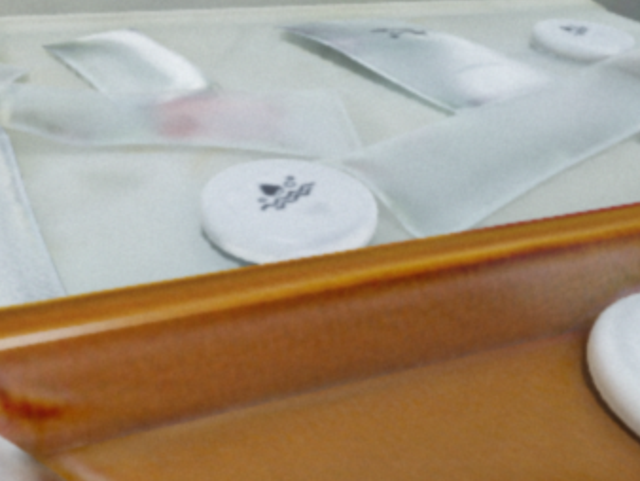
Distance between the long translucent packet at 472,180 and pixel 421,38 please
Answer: Around 0.112 m.
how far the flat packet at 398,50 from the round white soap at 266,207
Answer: Around 0.140 m.
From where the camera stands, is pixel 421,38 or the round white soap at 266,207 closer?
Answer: The round white soap at 266,207.
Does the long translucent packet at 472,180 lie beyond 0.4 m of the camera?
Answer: No.
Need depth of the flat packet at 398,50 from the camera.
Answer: Around 0.271 m.
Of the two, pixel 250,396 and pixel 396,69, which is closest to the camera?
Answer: Pixel 250,396.
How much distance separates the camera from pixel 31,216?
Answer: Around 0.149 m.
